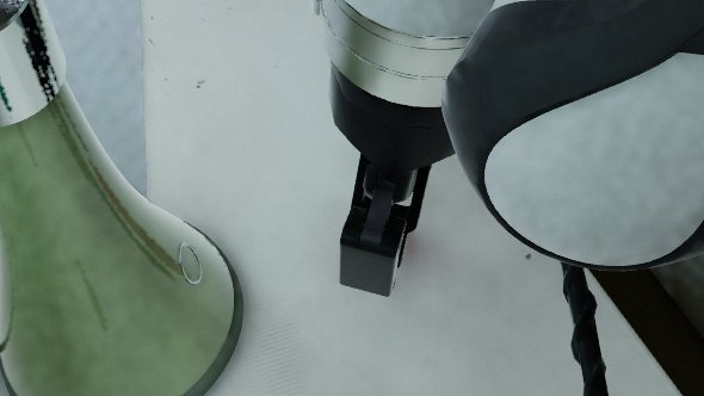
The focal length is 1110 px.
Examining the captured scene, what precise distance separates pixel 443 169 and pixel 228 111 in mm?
143

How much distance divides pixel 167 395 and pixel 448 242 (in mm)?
183

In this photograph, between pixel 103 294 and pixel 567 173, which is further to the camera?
pixel 103 294

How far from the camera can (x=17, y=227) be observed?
1.614 ft

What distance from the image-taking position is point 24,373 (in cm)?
57.1

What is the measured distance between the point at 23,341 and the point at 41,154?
0.138 metres

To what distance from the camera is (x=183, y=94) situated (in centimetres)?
71.7

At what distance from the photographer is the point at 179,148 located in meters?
0.693

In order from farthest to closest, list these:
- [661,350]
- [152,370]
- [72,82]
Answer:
[661,350] > [72,82] > [152,370]

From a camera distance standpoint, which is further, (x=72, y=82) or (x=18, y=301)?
(x=72, y=82)

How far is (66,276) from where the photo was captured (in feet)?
1.687

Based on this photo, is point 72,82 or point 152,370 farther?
point 72,82

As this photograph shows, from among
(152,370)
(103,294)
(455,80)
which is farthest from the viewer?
(152,370)

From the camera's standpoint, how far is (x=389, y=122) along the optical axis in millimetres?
483

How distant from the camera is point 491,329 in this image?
61.6 centimetres

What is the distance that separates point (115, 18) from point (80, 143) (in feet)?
0.982

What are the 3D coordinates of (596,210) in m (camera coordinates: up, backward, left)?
(-0.004, -0.315, -0.069)

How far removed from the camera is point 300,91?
71.4 cm

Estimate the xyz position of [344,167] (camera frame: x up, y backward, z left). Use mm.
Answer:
(19, -680, 5)

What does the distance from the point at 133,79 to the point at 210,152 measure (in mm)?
80

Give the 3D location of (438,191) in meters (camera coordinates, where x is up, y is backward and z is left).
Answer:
(0.004, -0.668, -0.052)

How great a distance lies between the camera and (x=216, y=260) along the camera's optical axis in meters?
0.617

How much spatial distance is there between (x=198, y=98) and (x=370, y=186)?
0.227m
